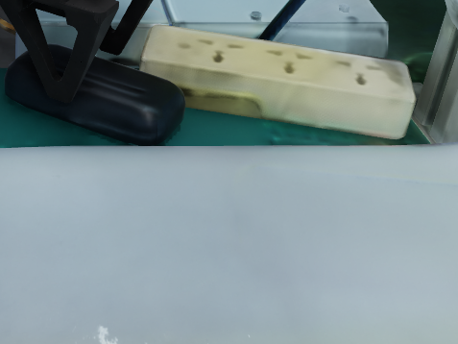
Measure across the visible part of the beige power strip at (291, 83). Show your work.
True size ≈ 16.9 cm
Opposite edges: (140, 60), (415, 102)
Apparent size = √((415 − 140)² + (102 − 60)²) = 278 px
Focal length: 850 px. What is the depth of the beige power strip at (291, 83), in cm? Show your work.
Depth = focal length × true size ÷ apparent size = 850 × 16.9 ÷ 278 = 51.7 cm
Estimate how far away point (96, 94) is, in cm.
48.9
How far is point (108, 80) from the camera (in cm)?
50.1
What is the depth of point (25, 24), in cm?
46.2
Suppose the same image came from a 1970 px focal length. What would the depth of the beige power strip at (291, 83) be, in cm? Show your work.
Depth = focal length × true size ÷ apparent size = 1970 × 16.9 ÷ 278 = 119.8 cm
